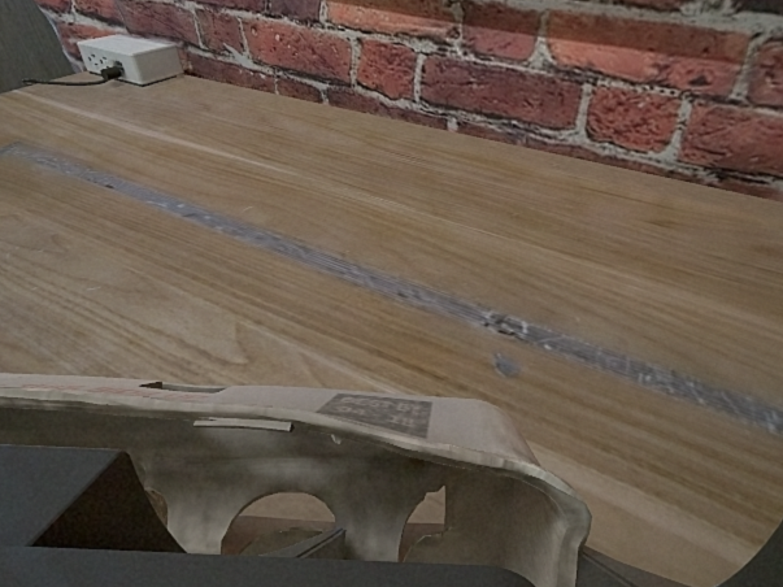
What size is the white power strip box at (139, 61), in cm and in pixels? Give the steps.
Physical size: about 15.7 cm
Edges: (79, 50), (184, 70)
Size in pixels = sqrt((184 - 79)^2 + (70 - 50)^2) = 107 px
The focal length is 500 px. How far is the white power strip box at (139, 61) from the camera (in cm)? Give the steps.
Depth = focal length * physical size / size in pixels = 500 * 15.7 / 107 = 73.4 cm
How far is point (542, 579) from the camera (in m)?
0.13
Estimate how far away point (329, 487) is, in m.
0.14
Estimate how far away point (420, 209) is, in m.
0.45
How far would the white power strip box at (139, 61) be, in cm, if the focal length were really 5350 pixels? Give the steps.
Depth = focal length * physical size / size in pixels = 5350 * 15.7 / 107 = 785.0 cm
